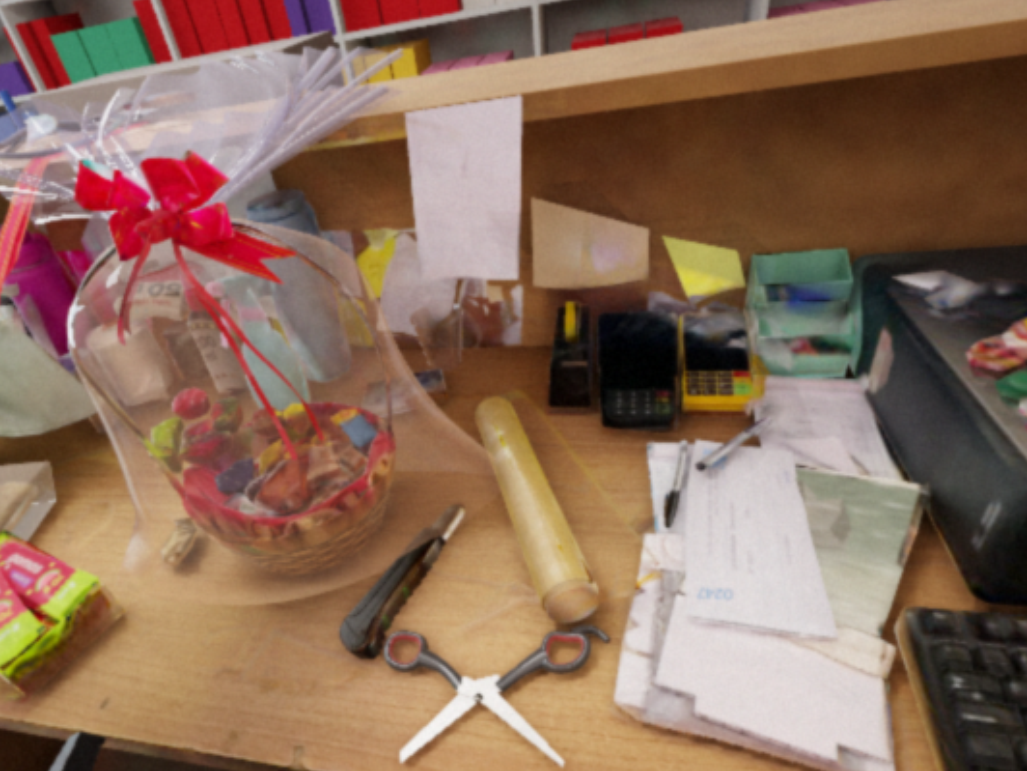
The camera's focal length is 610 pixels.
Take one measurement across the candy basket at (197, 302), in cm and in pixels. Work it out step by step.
Physical size ≈ 43.4 cm
Opposite edges: (155, 73), (277, 602)
Size in the image = √((277 − 155)² + (602 − 73)²) = 543 px
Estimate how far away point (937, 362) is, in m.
0.484
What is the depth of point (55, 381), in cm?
67.0
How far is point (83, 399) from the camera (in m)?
0.681
